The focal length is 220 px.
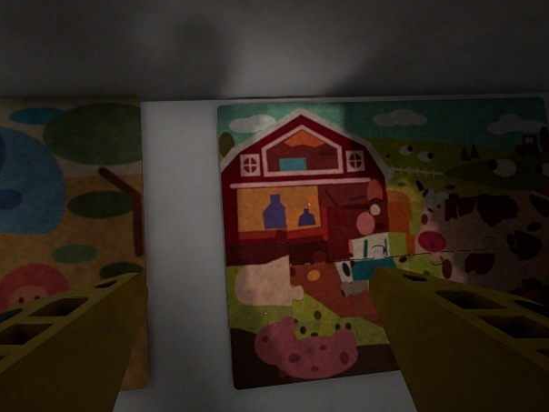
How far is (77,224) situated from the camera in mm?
151

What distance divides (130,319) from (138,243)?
0.331 ft

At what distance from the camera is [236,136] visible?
0.185 m

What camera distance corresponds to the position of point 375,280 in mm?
94

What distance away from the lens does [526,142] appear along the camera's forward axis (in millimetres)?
243

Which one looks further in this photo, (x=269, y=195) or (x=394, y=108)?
(x=394, y=108)

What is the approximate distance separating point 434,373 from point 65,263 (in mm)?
219

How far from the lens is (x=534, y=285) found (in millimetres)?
229

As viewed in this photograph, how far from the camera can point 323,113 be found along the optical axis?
0.667ft

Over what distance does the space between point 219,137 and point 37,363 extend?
0.551ft

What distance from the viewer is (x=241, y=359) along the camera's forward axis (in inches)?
6.64

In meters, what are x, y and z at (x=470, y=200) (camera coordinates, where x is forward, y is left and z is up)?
(0.225, -0.170, 0.004)

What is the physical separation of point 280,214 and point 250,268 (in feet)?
0.167

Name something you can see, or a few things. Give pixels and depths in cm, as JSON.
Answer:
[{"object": "farm puzzle board", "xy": [461, 141], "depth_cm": 22.9}]

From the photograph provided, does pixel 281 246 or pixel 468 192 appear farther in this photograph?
pixel 468 192

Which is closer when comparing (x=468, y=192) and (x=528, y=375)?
(x=528, y=375)

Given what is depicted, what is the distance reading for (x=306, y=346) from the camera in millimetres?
181

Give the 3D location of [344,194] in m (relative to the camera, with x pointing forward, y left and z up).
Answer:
(0.200, -0.057, 0.010)
